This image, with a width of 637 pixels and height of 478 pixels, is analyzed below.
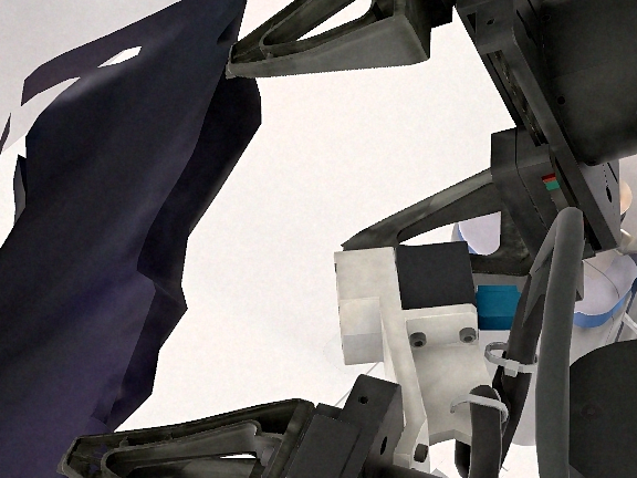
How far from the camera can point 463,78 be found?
1.334 m

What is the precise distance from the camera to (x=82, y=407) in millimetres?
750

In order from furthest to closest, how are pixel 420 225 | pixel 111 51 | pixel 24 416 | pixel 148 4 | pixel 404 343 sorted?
pixel 148 4, pixel 111 51, pixel 420 225, pixel 24 416, pixel 404 343

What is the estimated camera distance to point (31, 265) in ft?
2.785

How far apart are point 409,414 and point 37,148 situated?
26.4cm

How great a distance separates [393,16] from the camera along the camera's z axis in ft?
2.317

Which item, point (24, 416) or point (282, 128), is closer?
point (24, 416)

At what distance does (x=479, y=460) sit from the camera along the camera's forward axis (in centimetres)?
71.6

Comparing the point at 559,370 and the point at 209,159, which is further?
the point at 209,159

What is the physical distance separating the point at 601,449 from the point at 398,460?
0.348ft

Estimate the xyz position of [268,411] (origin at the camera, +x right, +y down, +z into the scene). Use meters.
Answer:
(-0.016, 0.053, 0.710)

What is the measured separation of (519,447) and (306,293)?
14.2cm

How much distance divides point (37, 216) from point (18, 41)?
25.15 inches

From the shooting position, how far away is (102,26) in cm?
151.4

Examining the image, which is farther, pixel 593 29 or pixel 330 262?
pixel 330 262

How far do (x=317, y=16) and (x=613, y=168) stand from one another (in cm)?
11.6

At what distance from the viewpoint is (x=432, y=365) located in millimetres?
740

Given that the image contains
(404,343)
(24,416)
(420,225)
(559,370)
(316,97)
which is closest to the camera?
(559,370)

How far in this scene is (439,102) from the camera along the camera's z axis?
132.1 centimetres

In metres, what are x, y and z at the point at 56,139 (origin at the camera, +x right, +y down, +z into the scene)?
(-0.103, -0.039, 0.904)

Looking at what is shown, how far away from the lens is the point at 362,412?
67.4cm

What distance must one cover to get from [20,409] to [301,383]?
17.26 inches

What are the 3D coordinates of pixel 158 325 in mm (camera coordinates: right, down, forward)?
(-54, 29, 774)
